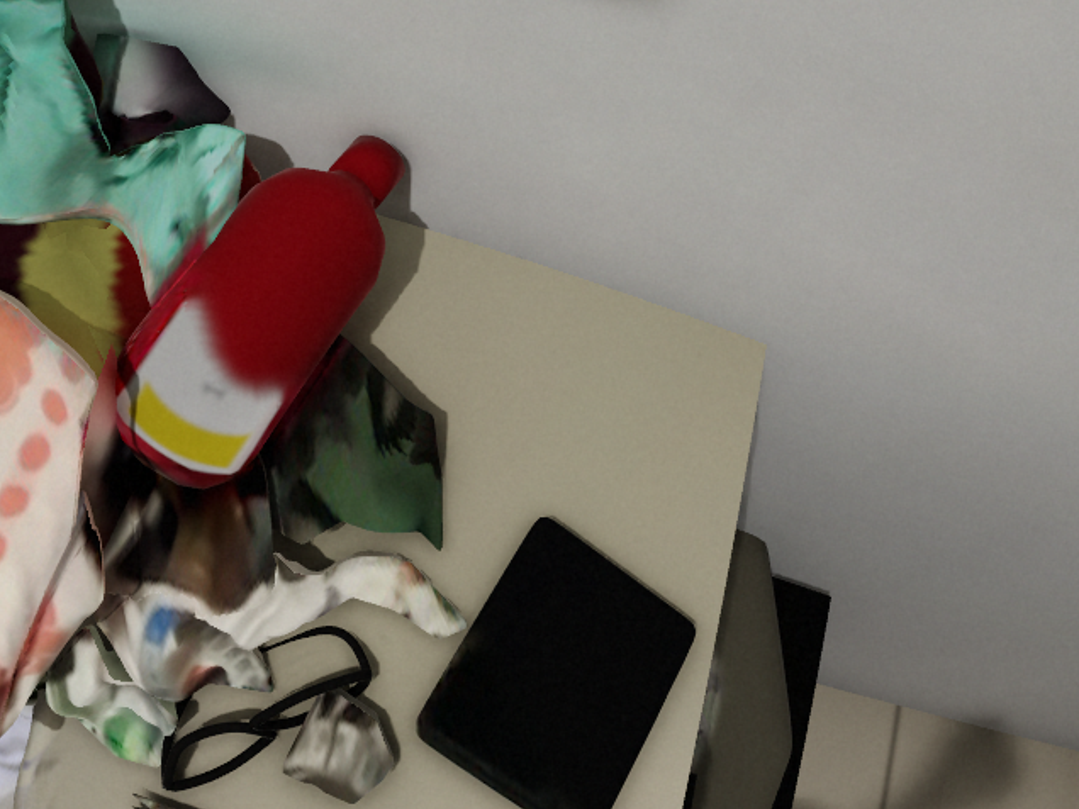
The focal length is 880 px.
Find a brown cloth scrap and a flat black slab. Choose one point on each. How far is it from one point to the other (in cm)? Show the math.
Brown cloth scrap: at (146, 553), depth ≈ 39.2 cm
Flat black slab: at (562, 663), depth ≈ 46.8 cm
Offset across the image ≈ 21.2 cm
Depth offset = 46.8 - 39.2 = 7.6 cm
Distance = √(offset across the image² + depth offset²) = √(21.2² + 7.6²) = 22.5 cm
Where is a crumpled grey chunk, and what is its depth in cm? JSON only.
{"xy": [346, 736], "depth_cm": 41.8}
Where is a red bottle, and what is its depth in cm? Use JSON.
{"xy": [189, 401], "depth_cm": 37.0}
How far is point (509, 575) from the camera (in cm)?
47.4
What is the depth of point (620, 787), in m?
0.457
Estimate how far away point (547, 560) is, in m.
0.482
